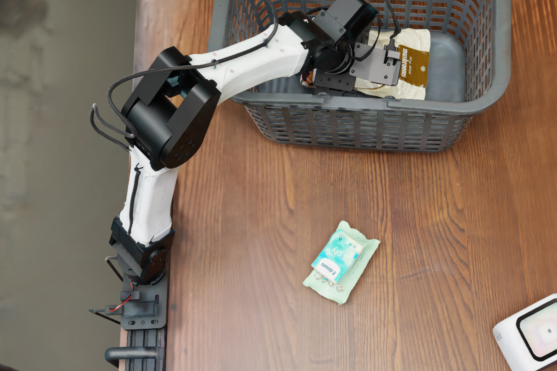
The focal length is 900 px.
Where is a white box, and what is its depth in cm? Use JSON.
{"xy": [556, 322], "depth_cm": 138.9}
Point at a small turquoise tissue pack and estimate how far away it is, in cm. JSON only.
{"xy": [348, 253], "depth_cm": 143.2}
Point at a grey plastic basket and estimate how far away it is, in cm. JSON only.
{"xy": [334, 116], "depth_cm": 136.8}
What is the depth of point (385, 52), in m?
1.411
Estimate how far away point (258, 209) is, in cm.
150.9
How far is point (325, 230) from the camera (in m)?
1.494
